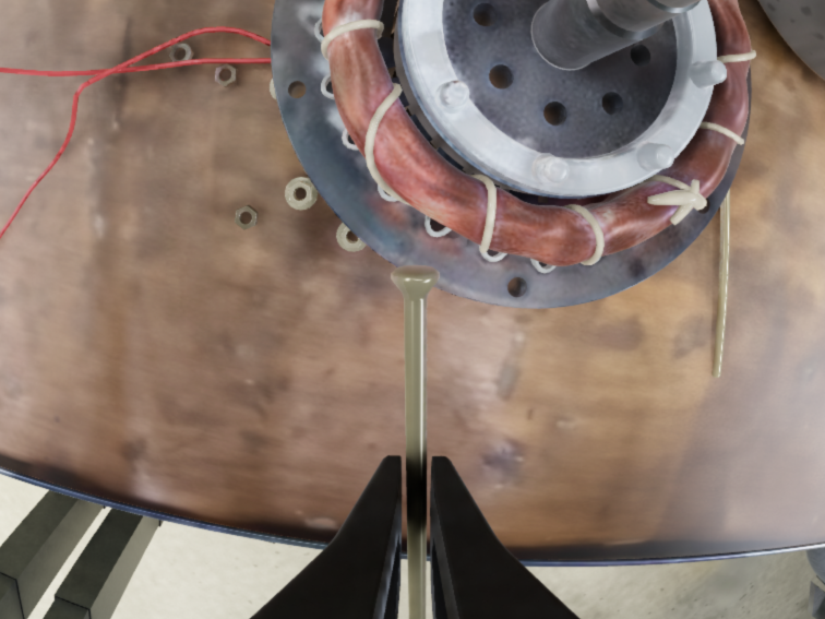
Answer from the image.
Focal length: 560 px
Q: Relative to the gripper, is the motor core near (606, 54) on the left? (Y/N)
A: N.
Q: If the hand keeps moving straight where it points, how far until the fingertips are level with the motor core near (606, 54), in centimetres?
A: ~2.9 cm.
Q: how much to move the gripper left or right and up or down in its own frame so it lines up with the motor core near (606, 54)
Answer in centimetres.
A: 3.7 cm to the right, 7.8 cm up.
